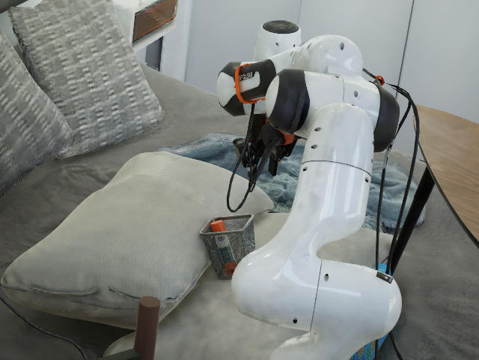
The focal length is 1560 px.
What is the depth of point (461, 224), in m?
2.92
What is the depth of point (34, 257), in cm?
311.4
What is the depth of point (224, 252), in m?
3.20
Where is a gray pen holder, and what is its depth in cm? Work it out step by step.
Pixel: (212, 259)
Endpoints: (206, 249), (255, 244)
Span in pixels = √((255 − 206)² + (249 − 244)²) = 49 px
Actual span ≈ 10.6 cm
Distance = focal length × actual span ÷ span in pixels = 1560 × 10.6 ÷ 49 = 337.5 cm
